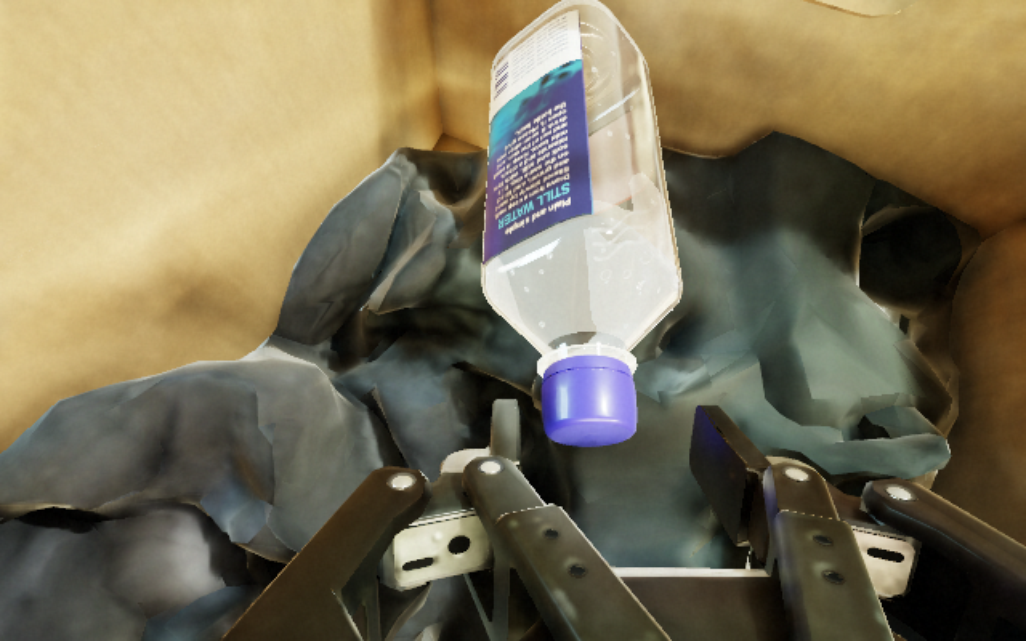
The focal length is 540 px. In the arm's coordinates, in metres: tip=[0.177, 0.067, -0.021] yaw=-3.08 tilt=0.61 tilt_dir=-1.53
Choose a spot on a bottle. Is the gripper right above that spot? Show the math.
Bottle: at (566, 271)
Going straight down, the gripper lands at: (590, 435)
Gap right in the picture ≈ -0.011 m
Gap up in the picture ≈ 0.046 m
Picture right, in the arm's axes = (cos(yaw), sin(yaw)) = (cos(-3.08), sin(-3.08)) = (-0.998, -0.062)
Picture up, in the arm's axes = (-sin(yaw), cos(yaw)) = (0.062, -0.998)
Move = gap right × picture right + gap up × picture up = -0.011 × (-0.998, -0.062) + 0.046 × (0.062, -0.998) = (0.014, -0.045) m
Goal = tip + move = (0.177, 0.067) + (0.014, -0.045) = (0.191, 0.022) m
Length of the move = √(0.014² + (-0.045)²) = 0.047 m
Lined up (within 0.02 m)? 0.047 ≥ 0.02, so no
